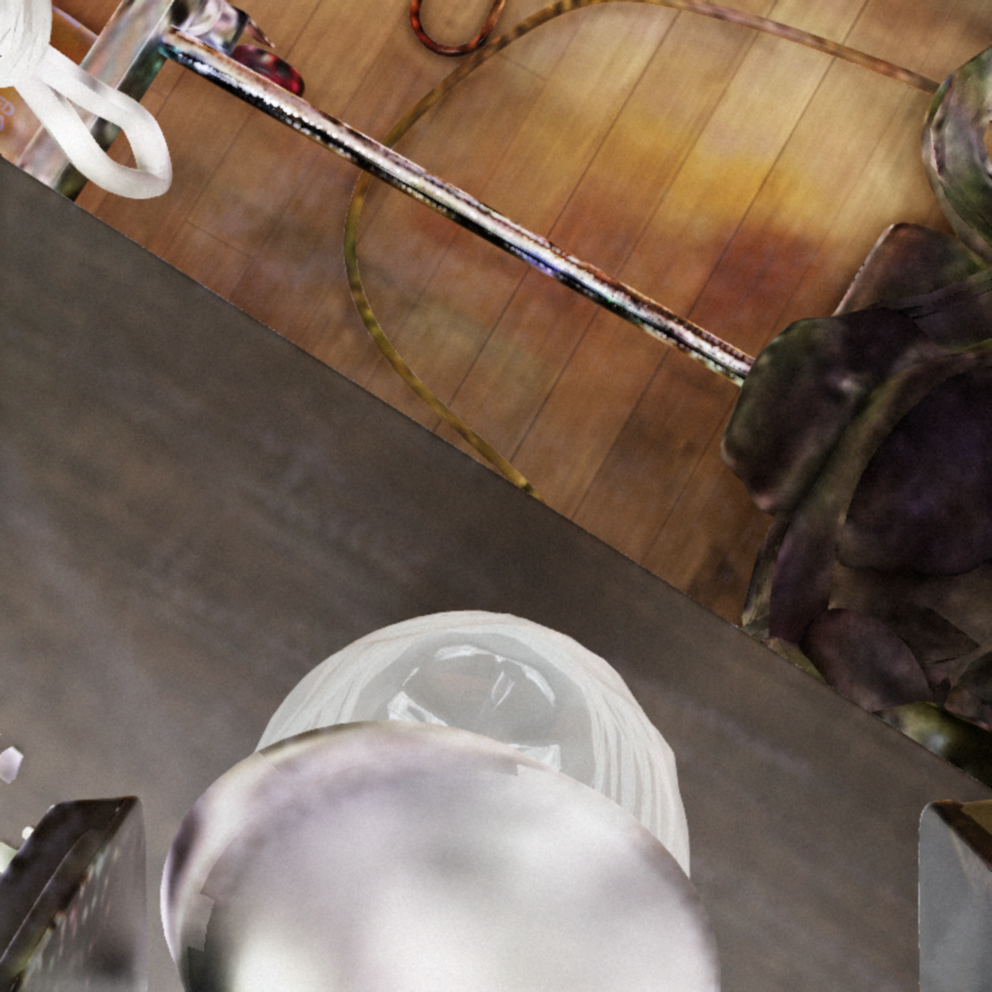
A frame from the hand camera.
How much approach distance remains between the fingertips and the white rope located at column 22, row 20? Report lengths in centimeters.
Estimated 3.0 centimeters.
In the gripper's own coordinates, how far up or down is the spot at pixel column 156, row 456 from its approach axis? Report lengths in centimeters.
The gripper's vertical error to the spot at pixel column 156, row 456, expressed in its own frame, is 1.4 centimeters up.
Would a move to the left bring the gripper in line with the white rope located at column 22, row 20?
yes
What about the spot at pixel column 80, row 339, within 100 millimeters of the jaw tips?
no
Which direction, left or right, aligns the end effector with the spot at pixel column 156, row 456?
Left, that's it.
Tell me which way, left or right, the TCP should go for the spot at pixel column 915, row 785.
Right, that's it.
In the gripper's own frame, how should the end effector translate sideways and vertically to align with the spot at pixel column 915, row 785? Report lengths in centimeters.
Move 10.1 centimeters to the right and 6.7 centimeters down.
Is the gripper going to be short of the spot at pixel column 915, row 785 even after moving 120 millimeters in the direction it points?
yes
